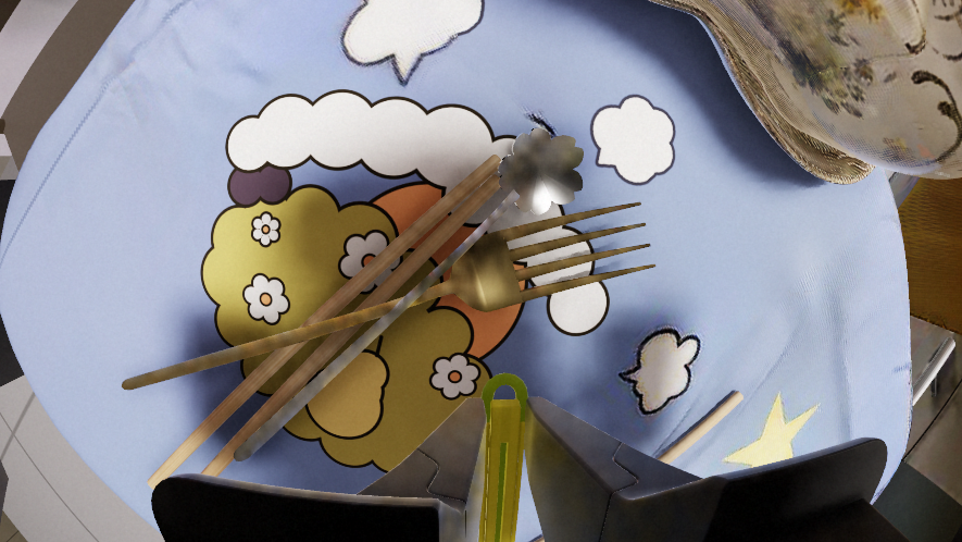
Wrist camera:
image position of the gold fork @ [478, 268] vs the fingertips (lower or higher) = Higher
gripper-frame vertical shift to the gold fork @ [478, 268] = 0.029 m up
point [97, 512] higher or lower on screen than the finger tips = Lower
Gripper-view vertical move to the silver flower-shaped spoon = Up
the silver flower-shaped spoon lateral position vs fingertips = 0.021 m right
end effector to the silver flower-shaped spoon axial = 0.047 m
